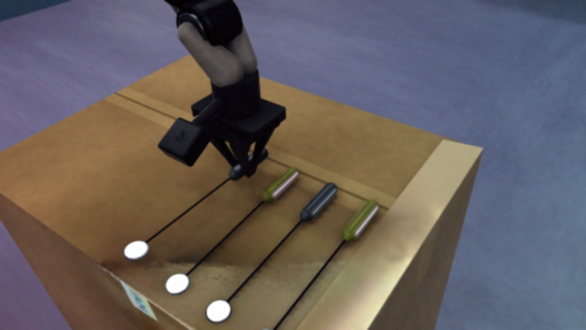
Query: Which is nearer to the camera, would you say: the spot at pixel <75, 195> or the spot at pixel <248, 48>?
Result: spot at pixel <248, 48>
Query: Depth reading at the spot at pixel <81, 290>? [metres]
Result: 0.672
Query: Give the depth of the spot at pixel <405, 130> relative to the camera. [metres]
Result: 0.718
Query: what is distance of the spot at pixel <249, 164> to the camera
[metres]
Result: 0.594
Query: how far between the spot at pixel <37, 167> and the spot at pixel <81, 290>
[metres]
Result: 0.189
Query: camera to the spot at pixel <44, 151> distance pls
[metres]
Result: 0.700
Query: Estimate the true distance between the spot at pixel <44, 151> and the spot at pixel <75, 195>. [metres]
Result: 0.133
